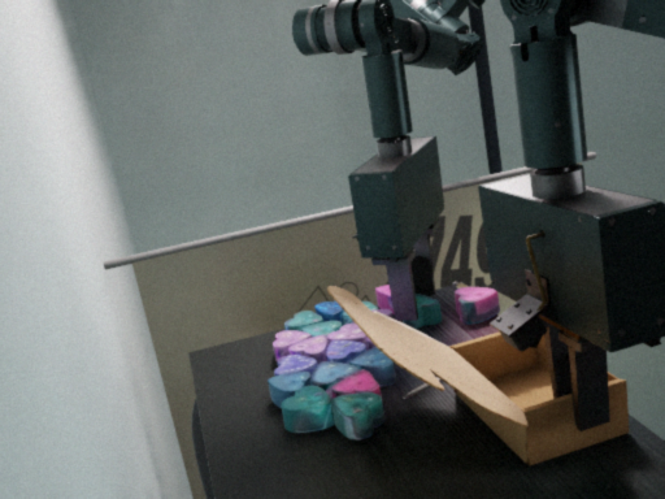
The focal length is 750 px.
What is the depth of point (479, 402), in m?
0.480
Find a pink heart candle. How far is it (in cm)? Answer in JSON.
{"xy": [477, 309], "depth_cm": 77.3}
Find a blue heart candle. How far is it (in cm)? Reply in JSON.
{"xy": [279, 394], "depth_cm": 66.8}
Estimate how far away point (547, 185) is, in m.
0.480
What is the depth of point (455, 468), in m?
0.551
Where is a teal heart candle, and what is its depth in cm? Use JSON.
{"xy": [351, 419], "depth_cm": 60.1}
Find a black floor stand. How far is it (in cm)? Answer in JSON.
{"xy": [476, 22], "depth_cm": 137.2}
